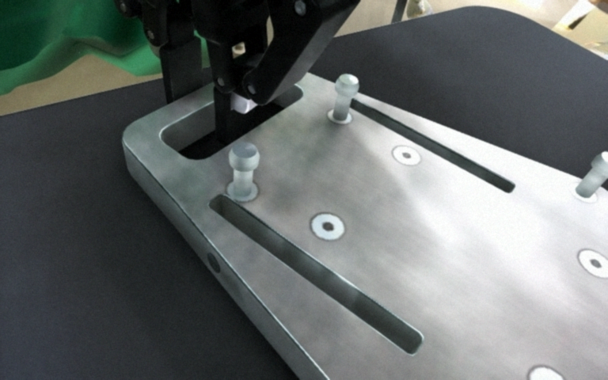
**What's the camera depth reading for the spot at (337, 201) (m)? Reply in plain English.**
The camera is separated from the spot at (337, 201) by 0.197m.

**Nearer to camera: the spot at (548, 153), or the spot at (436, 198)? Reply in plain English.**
Of the spot at (548, 153) and the spot at (436, 198), nearest the camera position is the spot at (436, 198).

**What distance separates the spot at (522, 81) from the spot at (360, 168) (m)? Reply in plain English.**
The 3D distance between the spot at (522, 81) and the spot at (360, 168) comes to 0.206m.

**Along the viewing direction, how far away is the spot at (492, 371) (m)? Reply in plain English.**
The spot at (492, 371) has a depth from the camera of 0.151m.

